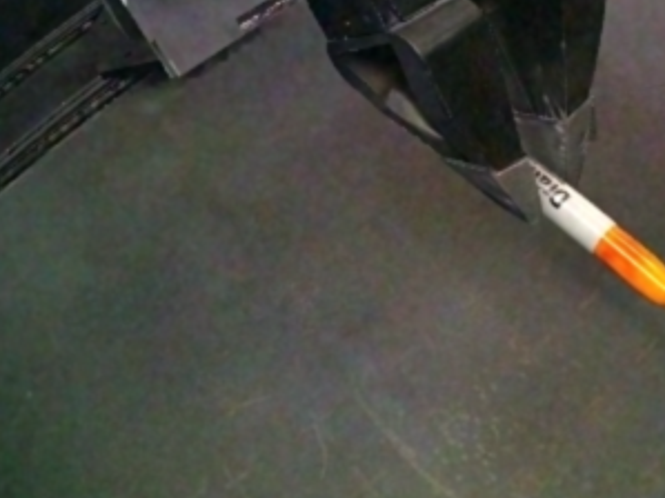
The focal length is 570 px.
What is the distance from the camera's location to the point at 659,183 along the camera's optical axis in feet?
0.923

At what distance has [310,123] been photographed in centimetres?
38.2

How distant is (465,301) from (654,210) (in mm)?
117

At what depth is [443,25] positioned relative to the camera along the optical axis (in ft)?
0.372

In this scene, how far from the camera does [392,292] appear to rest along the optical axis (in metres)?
0.296

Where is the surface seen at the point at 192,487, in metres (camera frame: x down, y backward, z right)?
(0.122, -0.269, -0.073)

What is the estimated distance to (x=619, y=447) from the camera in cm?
22.1

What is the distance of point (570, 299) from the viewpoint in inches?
10.42

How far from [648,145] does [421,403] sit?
19.9cm

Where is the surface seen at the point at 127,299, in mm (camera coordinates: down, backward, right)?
(32, -347, -130)

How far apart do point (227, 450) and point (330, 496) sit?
59mm

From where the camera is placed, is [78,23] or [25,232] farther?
[78,23]

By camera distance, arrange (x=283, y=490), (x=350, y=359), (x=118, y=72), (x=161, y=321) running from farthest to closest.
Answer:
(x=118, y=72) > (x=161, y=321) > (x=350, y=359) > (x=283, y=490)

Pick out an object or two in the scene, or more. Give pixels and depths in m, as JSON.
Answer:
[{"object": "marker pen", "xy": [586, 227], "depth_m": 0.153}]

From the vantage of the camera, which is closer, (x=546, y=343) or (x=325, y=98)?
(x=546, y=343)

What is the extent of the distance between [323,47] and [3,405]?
35.0cm

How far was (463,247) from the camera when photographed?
0.298 meters

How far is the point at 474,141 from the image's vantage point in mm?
135
